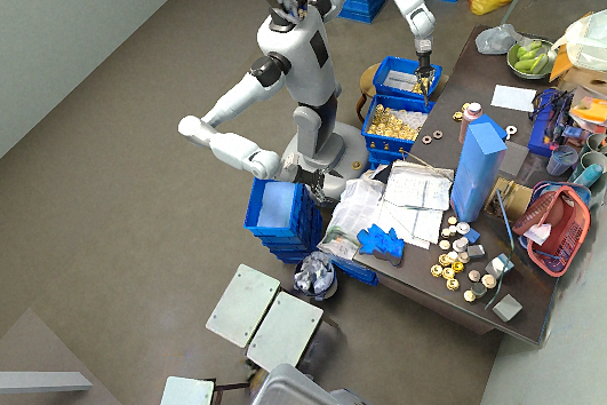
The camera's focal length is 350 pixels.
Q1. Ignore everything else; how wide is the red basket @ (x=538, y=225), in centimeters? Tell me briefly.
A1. Best guess: 22.8 centimetres.

